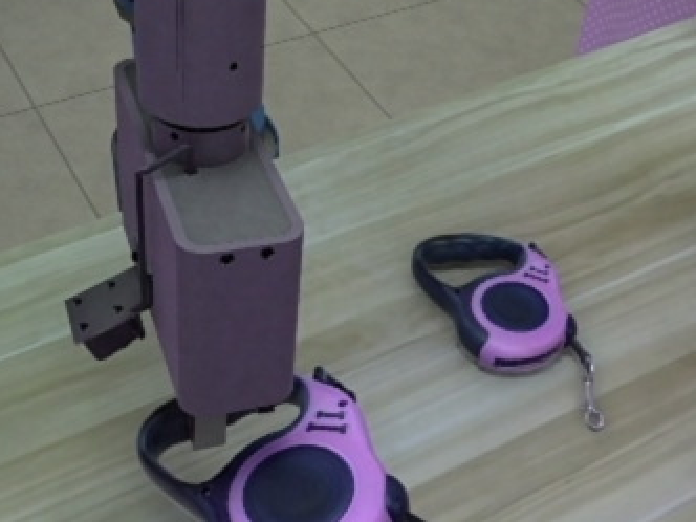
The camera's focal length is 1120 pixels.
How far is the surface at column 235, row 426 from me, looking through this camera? 28.7 in
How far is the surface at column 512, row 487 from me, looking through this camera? 27.8 in
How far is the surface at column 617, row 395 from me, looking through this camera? 30.1 in
